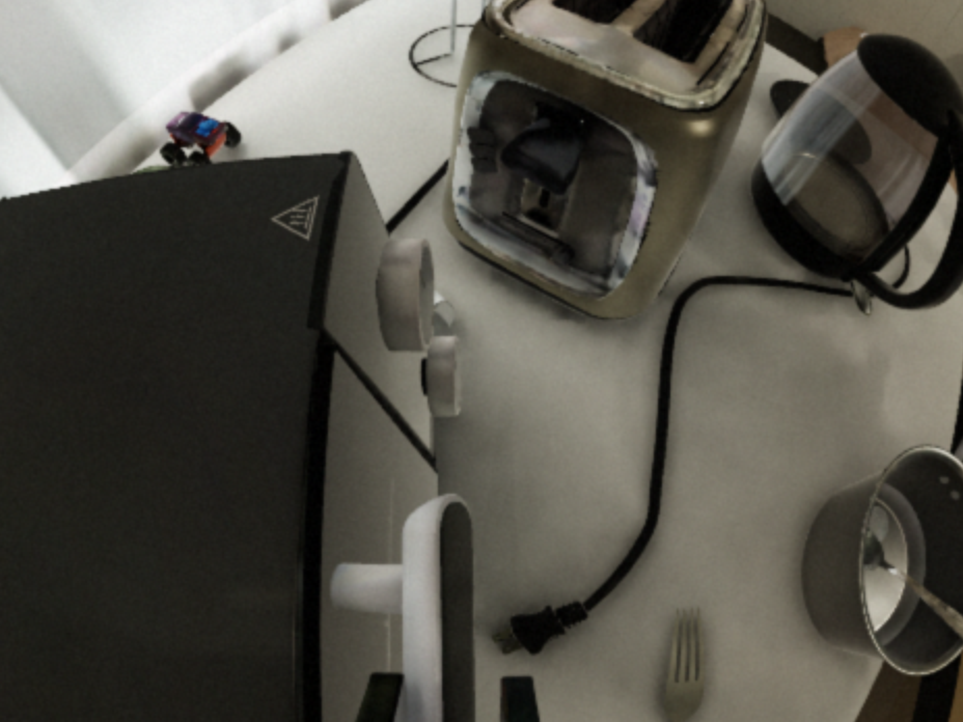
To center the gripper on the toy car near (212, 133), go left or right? left
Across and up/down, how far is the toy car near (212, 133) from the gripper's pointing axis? left 215 millimetres, up 253 millimetres
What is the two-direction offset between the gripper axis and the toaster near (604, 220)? right 80 millimetres, up 147 millimetres
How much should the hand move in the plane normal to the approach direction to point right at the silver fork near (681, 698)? right 135 millimetres, down 143 millimetres
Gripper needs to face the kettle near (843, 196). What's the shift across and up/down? right 289 millimetres, up 191 millimetres
